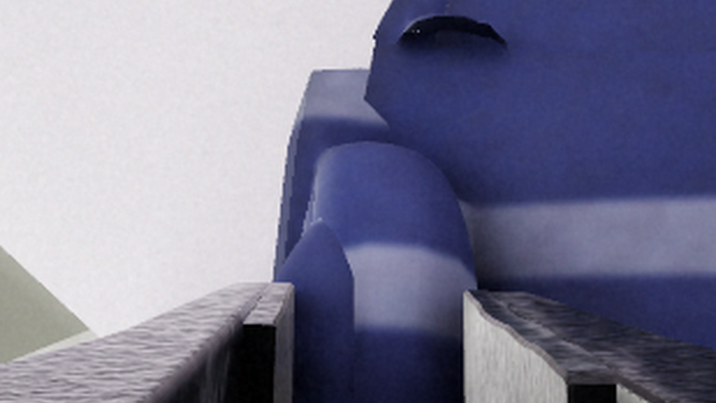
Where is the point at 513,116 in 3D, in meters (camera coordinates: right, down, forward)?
(0.014, -0.008, 0.126)

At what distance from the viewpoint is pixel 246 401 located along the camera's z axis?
0.265 ft

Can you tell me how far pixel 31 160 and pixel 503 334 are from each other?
83.5cm

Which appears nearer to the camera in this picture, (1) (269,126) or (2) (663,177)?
(2) (663,177)

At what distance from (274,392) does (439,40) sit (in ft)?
0.196

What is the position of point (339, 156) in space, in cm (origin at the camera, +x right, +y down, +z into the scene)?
(-0.2, -0.4, 11.9)

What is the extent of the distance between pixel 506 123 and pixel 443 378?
1.26 inches

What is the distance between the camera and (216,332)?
0.071m

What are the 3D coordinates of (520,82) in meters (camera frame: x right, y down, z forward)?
(0.015, -0.011, 0.128)

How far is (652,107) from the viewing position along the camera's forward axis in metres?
0.123

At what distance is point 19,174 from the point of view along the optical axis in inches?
35.11

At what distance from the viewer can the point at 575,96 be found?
125 mm

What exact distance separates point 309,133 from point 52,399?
0.079m

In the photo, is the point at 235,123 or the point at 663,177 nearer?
the point at 663,177

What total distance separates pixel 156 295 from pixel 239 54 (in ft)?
0.901

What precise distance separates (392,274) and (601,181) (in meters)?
0.026

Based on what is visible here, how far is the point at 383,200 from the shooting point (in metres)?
0.109

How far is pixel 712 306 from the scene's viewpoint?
0.113 m

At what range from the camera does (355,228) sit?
108 millimetres

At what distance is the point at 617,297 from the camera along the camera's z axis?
116 millimetres
